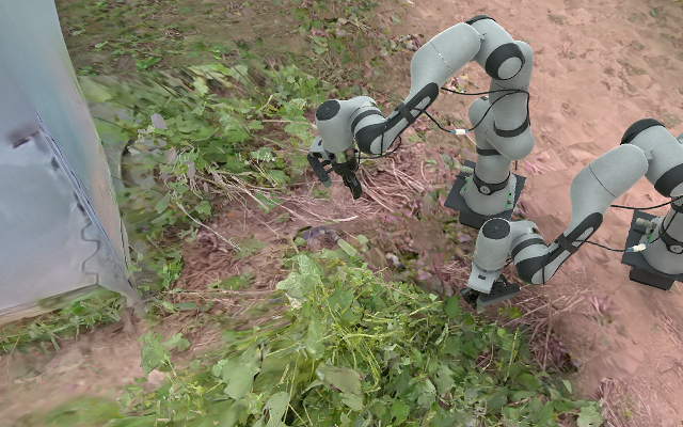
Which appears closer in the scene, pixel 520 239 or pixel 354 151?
pixel 520 239

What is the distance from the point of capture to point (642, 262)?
2.123m

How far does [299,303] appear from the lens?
192.8cm

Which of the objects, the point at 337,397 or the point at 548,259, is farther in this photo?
the point at 337,397

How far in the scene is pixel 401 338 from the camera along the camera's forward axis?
6.469 feet

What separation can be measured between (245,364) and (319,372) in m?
0.189

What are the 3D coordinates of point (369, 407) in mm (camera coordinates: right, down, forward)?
(77, 526, 1811)

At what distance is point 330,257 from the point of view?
2151 millimetres

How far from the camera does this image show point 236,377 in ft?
5.523

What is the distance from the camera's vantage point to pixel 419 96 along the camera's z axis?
5.651 ft

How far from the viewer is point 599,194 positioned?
1628 millimetres

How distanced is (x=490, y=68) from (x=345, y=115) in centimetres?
39.8

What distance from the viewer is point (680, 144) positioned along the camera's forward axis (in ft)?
5.345

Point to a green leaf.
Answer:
(339,381)

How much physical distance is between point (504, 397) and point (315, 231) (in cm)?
83.8

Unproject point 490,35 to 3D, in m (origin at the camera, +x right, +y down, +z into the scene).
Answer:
(0.391, -0.467, 1.755)

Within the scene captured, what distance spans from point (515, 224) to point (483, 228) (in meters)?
0.089

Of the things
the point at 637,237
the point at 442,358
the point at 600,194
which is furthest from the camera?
the point at 637,237
